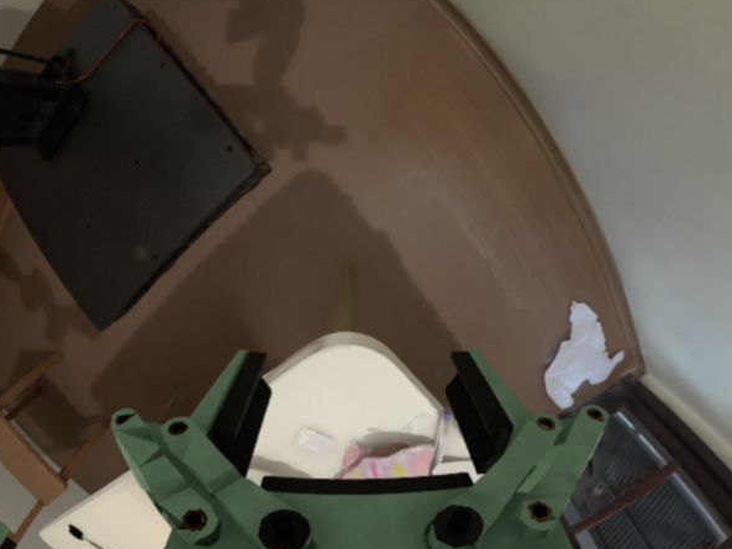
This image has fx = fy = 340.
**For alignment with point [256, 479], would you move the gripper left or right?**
left

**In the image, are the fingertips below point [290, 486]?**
No.

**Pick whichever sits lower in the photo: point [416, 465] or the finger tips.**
Point [416, 465].

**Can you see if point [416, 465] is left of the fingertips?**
No.

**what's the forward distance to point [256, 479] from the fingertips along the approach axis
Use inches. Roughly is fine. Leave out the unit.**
2

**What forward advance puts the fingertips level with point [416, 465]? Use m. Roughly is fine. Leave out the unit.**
0.06

